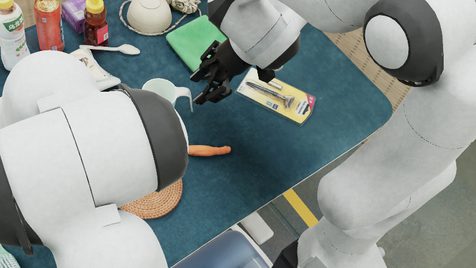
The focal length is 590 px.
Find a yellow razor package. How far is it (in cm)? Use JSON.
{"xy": [257, 92], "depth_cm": 145.7}
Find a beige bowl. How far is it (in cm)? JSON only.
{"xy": [149, 8], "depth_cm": 147.6}
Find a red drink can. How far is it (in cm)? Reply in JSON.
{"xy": [48, 10], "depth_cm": 130.3}
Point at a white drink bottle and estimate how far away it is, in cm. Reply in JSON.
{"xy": [12, 25], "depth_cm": 124.6}
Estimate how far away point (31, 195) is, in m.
0.510
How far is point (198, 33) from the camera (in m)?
1.500
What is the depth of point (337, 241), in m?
1.095
